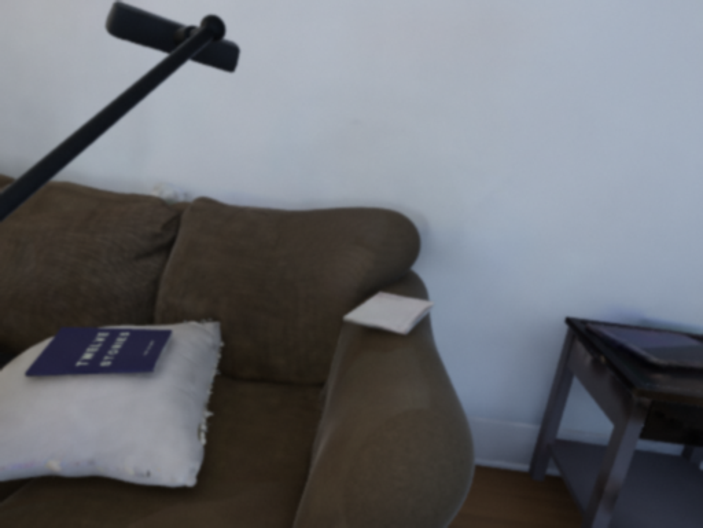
Need to know how much deeper the spot at [224, 134] is than the white rectangular slab located at [386, 316].

Around 49.6cm deeper.

Need to know how much deeper the dark flat slab located at [657, 354] is than the white pillow located at [114, 437].

Around 49.9cm deeper.

Need to know how much deeper the spot at [301, 113] is than the purple book located at [131, 352].

Around 49.5cm deeper.

distance from camera to the spot at [433, 479]?

It's roughly 61.5cm from the lens.

the depth at the spot at [73, 455]?

76.9cm from the camera.

Is the spot at [445, 121] nearer the camera than the spot at [175, 28], or is it the reverse?

It's the spot at [175, 28].

